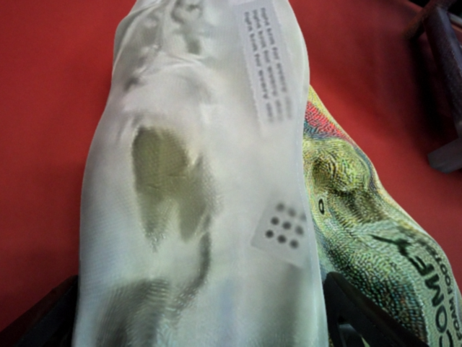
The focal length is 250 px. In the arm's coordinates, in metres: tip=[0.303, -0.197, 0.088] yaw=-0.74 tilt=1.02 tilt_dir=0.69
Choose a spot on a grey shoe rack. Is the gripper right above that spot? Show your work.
Grey shoe rack: pixel (452, 56)
Going straight down, the gripper lands at: (199, 286)
Error right in the image ≈ 0.236 m
Error up in the image ≈ 0.197 m
Image right, in the arm's axes = (cos(yaw), sin(yaw)) = (cos(-0.74), sin(-0.74)) = (0.738, -0.674)
Image up, in the arm's axes = (-sin(yaw), cos(yaw)) = (0.674, 0.738)
Move = error right × image right + error up × image up = 0.236 × (0.738, -0.674) + 0.197 × (0.674, 0.738) = (0.307, -0.014) m
New position = tip + move = (0.303, -0.197) + (0.307, -0.014) = (0.610, -0.211) m
Distance to move = √(0.307² + (-0.014)²) = 0.307 m
Lined up (within 0.02 m)? 0.307 ≥ 0.02, so no
